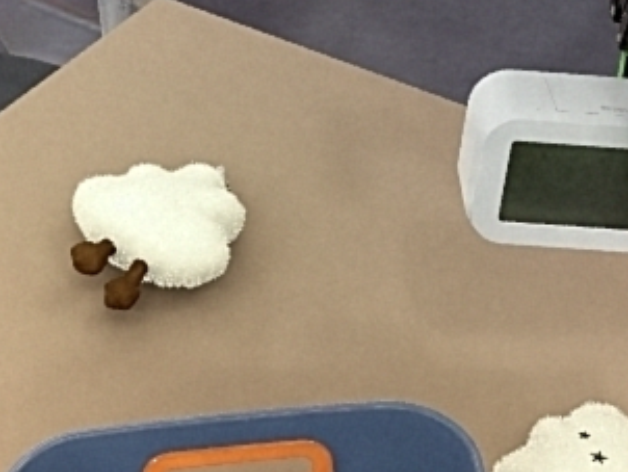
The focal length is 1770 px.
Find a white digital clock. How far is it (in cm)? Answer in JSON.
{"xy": [520, 167], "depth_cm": 80.0}
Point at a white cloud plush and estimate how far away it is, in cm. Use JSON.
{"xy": [198, 213], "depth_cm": 96.1}
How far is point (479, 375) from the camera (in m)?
0.895
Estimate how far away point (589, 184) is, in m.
0.803
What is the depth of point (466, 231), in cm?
98.7
